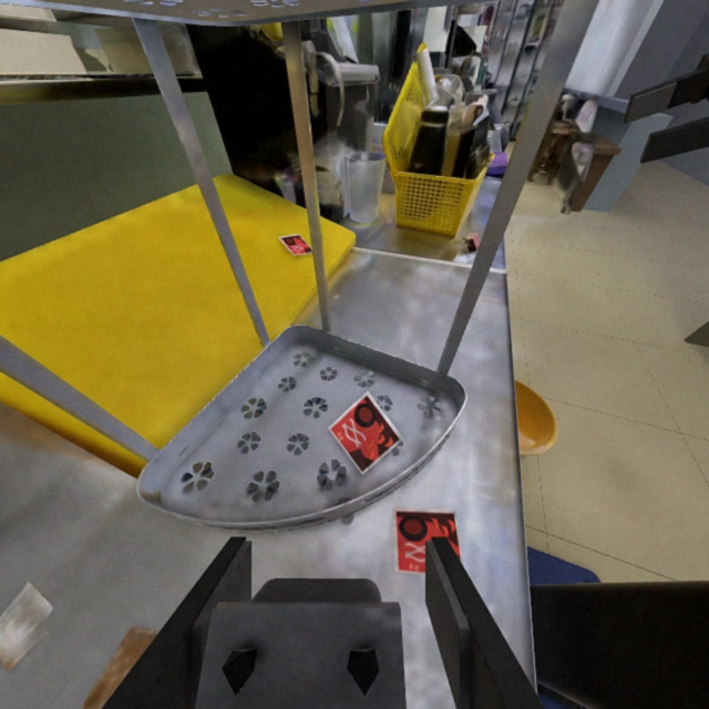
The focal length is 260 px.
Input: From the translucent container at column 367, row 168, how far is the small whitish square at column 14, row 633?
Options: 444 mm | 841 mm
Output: 841 mm
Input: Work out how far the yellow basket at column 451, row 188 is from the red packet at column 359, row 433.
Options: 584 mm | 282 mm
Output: 584 mm
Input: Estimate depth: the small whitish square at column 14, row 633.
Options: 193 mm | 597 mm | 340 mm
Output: 193 mm
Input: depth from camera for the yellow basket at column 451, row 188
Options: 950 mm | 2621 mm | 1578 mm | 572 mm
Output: 572 mm
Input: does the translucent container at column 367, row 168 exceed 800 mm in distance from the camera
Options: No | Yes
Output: No
